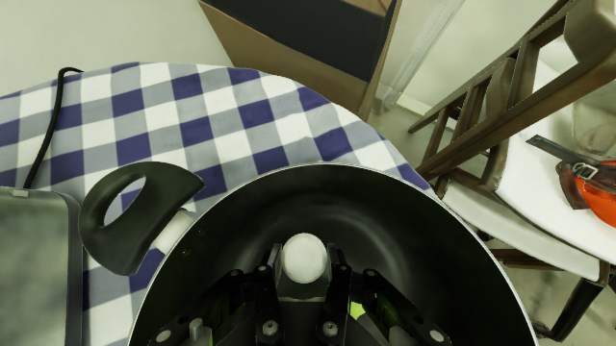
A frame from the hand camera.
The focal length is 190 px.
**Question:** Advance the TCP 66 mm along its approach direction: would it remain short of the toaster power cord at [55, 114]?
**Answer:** yes

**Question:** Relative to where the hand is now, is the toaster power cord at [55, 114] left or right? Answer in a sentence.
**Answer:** Horizontally, the toaster power cord at [55, 114] is offset from the gripper to the left.

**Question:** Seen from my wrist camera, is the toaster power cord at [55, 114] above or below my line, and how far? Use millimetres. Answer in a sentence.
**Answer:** The gripper's vertical error to the toaster power cord at [55, 114], expressed in its own frame, is 149 mm up.

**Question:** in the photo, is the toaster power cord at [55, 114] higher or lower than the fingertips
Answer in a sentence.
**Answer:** In the photo, the toaster power cord at [55, 114] appears higher than the fingertips.

